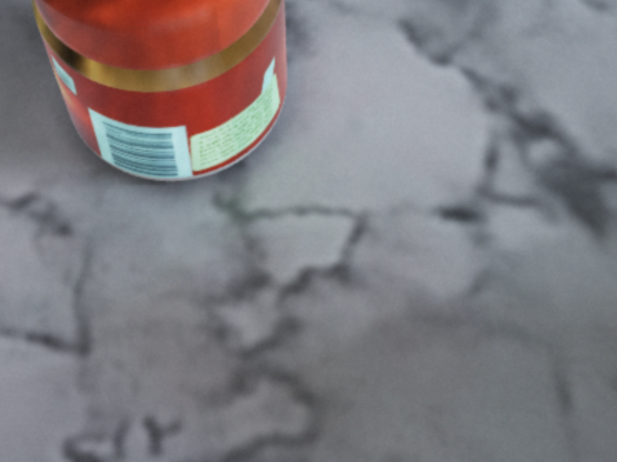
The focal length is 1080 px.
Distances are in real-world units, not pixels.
Operator: how far away is point <429, 424> from point <438, 69>
Tell me briefly.
Robot: ~0.074 meters
Operator: Estimate, in the real 3D scene, the distance from point <93, 257> to point <352, 173>. Tell me briefly.
Robot: Approximately 0.053 meters.
Operator: Tell me the distance from the viewpoint to point <93, 257>. Tell me briefly.
Robot: The depth is 0.205 meters.
Operator: What's the z-distance of point <352, 173> from the camera? Tell me briefly.
Robot: Estimated at 0.212 meters.
